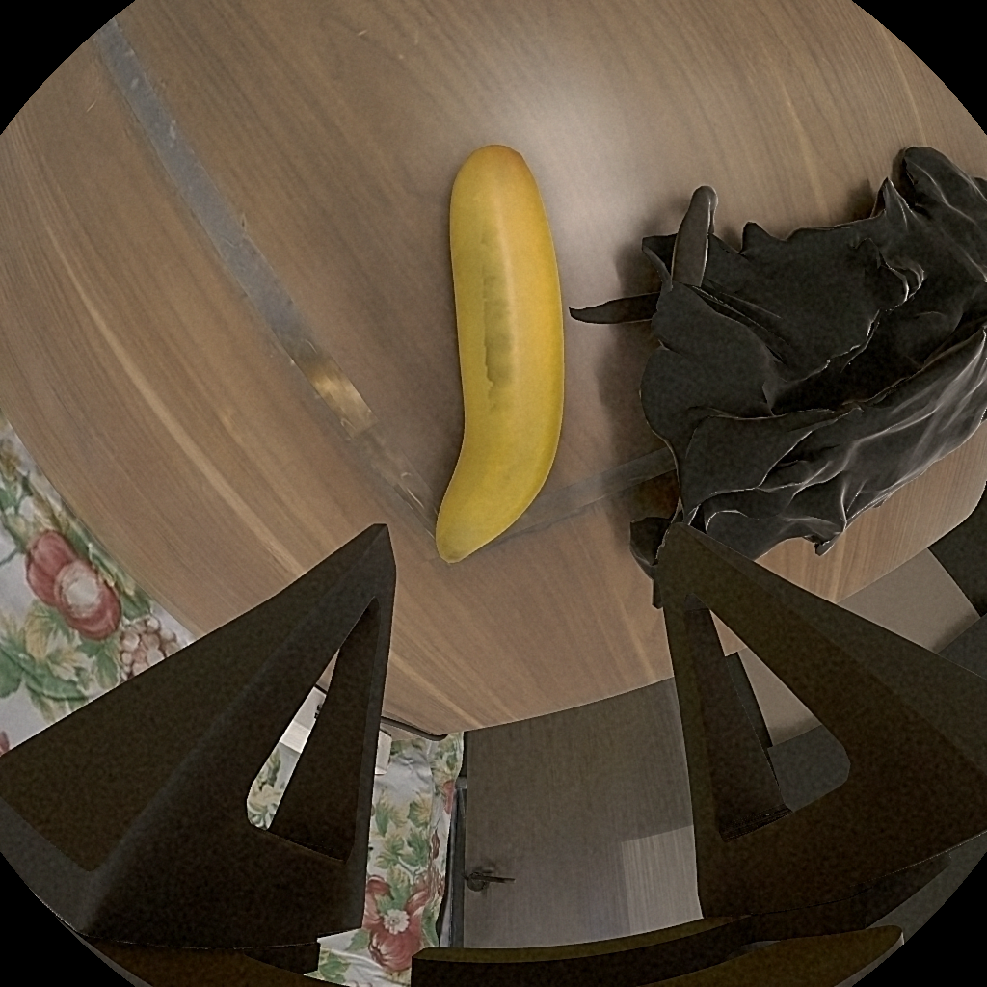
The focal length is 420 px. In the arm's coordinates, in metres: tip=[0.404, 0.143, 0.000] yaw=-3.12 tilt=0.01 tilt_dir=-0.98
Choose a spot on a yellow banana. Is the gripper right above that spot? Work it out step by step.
Yellow banana: pixel (504, 333)
Going straight down, the gripper lands at: (516, 407)
Offset right in the picture: about -0.004 m
Offset up in the picture: about 0.026 m
Picture right, in the arm's axes = (cos(yaw), sin(yaw)) = (cos(-3.12), sin(-3.12)) = (-1.000, -0.022)
Picture up, in the arm's axes = (-sin(yaw), cos(yaw)) = (0.022, -1.000)
Move = offset right * picture right + offset up * picture up = -0.004 * (-1.000, -0.022) + 0.026 * (0.022, -1.000) = (0.005, -0.026) m
New position = tip + move = (0.404, 0.143) + (0.005, -0.026) = (0.409, 0.117) m
Distance to move = sqrt(0.005^2 + (-0.026)^2) = 0.026 m
Lined up (within 0.02 m)? 0.026 >= 0.02, so no
